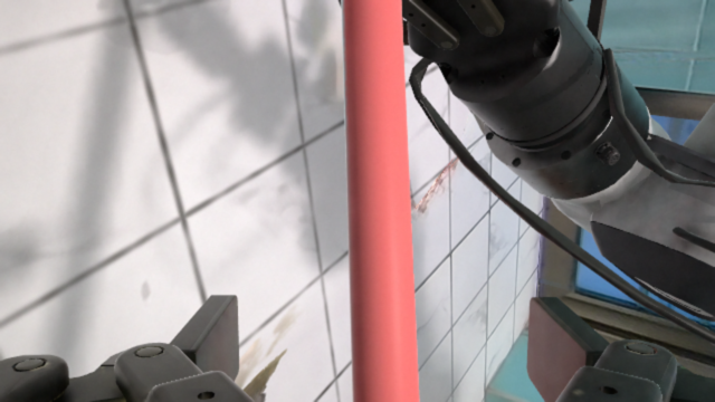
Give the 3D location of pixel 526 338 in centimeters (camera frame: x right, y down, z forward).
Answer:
(38.6, 31.5, 134.7)

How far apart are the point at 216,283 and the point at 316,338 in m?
0.185

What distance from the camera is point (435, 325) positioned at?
920 millimetres

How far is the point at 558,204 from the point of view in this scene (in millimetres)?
419

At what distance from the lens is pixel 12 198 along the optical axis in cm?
34.3

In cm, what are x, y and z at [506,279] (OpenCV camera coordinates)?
(29.9, 15.8, 118.2)

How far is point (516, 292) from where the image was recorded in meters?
1.261

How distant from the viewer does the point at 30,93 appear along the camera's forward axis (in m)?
0.339

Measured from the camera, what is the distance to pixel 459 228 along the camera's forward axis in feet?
3.020

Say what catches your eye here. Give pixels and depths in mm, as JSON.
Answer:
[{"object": "red broom", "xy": [368, 123], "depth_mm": 219}]

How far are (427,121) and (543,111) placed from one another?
1.475 feet

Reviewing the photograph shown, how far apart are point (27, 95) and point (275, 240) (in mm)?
260

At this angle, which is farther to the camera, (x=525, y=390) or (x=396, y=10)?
(x=525, y=390)

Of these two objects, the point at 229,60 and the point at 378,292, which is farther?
the point at 229,60

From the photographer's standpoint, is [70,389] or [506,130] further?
[506,130]

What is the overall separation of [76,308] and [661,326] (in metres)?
1.203

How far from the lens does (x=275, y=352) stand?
0.588 metres

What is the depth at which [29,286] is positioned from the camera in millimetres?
363
